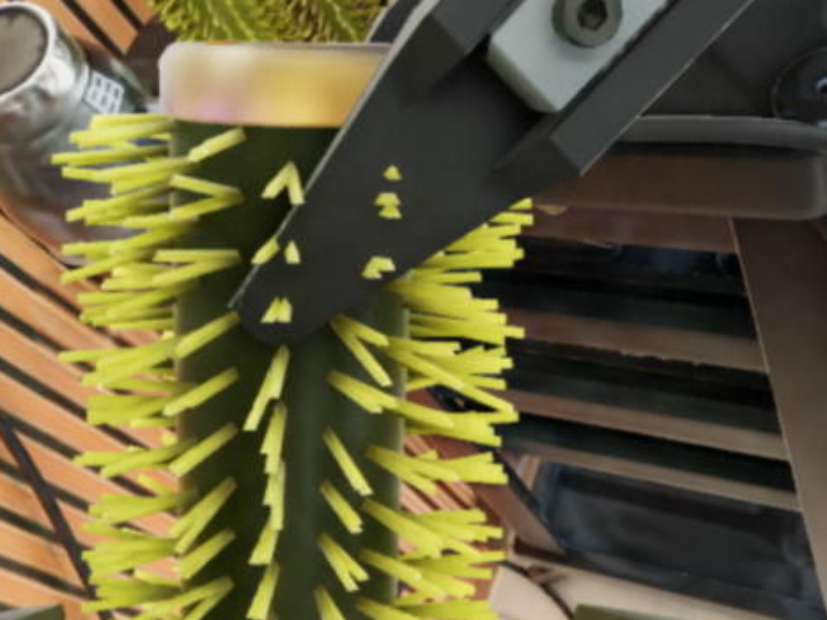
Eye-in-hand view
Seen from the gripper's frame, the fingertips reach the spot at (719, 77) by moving 15.9 cm to the right, 12.6 cm up and 27.3 cm forward.
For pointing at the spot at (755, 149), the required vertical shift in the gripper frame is up.
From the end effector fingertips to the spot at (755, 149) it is 31.5 cm.
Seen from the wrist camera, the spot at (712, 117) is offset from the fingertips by 15.0 cm to the right.
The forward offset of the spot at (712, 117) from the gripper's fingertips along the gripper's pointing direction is 25.5 cm.
